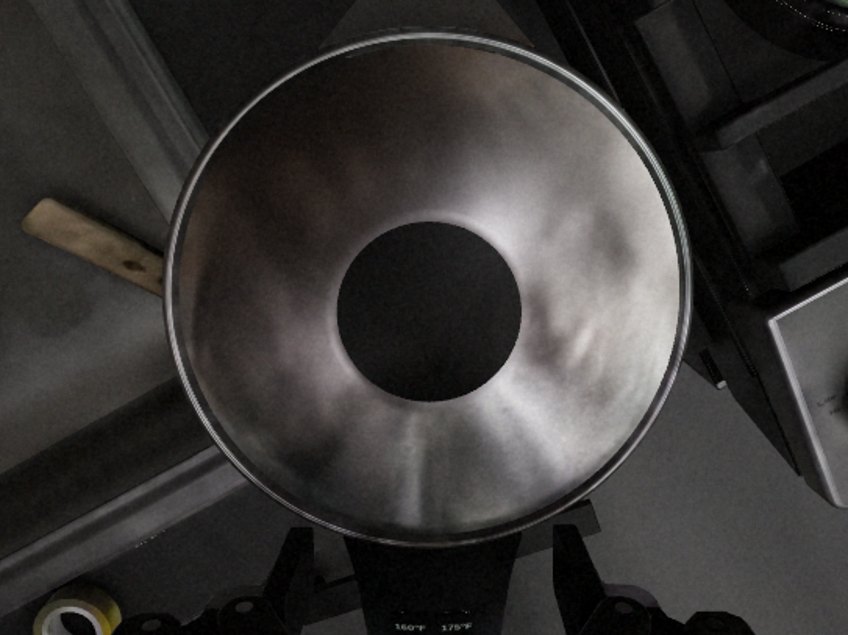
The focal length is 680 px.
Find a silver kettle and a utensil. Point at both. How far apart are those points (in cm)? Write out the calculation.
Silver kettle: pixel (453, 372), depth ~ 14.4 cm
Utensil: pixel (119, 248), depth ~ 48.3 cm
Gap in the image plane ~ 23.2 cm
Depth gap = 48.3 - 14.4 = 33.9 cm
Total distance = sqrt(gap in the image plane**2 + depth gap**2) = sqrt(23.2**2 + 33.9**2) = 41.1 cm
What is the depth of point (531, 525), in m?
0.159
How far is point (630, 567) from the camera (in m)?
1.358
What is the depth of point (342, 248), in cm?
14.0
